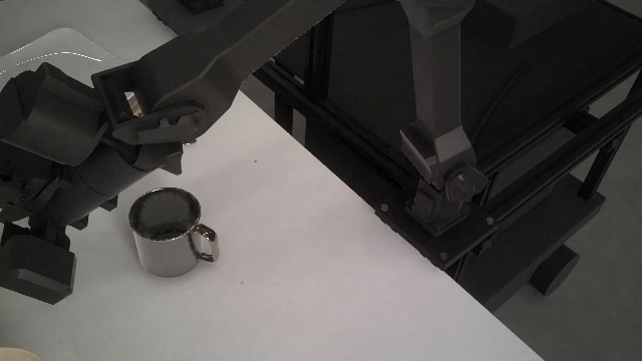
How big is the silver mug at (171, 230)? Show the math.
Actual size ≈ 10.9 cm
Endpoints: (155, 189), (188, 272)
Size in the image = √((188 − 155)² + (272 − 189)²) = 89 px
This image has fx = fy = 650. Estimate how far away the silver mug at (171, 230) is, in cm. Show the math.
Depth = focal length × actual size ÷ size in the image = 650 × 10.9 ÷ 89 = 79.6 cm
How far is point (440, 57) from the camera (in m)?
0.628
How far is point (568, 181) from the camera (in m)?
1.666
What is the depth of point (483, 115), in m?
1.074
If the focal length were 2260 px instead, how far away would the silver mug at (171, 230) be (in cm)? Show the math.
Depth = focal length × actual size ÷ size in the image = 2260 × 10.9 ÷ 89 = 276.8 cm
